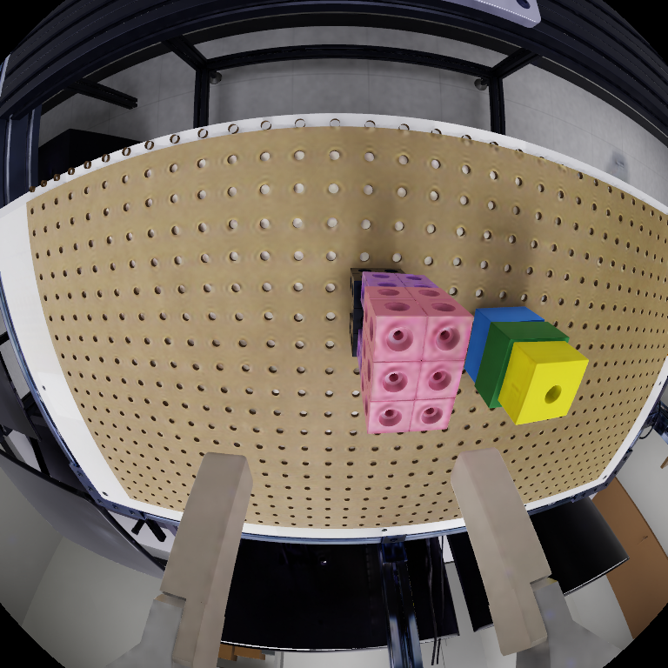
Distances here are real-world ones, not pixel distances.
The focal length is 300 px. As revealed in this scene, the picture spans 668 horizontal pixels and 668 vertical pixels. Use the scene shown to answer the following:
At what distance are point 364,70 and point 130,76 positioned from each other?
109.7 centimetres

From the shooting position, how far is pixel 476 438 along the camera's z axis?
0.995 ft

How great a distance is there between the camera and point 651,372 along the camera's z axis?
0.279m

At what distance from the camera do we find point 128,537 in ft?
1.675

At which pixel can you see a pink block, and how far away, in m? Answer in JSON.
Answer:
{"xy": [430, 355], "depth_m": 0.116}

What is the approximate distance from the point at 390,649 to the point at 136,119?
6.120 feet

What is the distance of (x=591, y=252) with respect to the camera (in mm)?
209

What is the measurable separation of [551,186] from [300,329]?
10.17 inches

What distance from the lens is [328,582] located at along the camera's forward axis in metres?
0.474

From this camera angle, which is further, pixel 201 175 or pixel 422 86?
pixel 422 86

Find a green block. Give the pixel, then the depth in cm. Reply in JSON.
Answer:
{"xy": [497, 330], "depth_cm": 19.3}

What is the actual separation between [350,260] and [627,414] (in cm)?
53.6

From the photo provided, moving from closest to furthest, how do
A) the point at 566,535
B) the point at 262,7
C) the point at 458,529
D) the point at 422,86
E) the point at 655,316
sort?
1. the point at 262,7
2. the point at 655,316
3. the point at 458,529
4. the point at 566,535
5. the point at 422,86

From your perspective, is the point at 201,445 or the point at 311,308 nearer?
the point at 311,308

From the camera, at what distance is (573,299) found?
0.231m

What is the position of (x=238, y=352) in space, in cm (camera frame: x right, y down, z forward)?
(-8.4, 1.7, 25.2)

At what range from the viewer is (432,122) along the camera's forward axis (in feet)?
0.577

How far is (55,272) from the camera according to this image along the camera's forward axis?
212 millimetres

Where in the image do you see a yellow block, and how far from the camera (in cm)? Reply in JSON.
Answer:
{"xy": [531, 381], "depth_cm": 15.4}

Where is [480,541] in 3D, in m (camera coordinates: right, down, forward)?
(0.047, 0.066, 0.070)
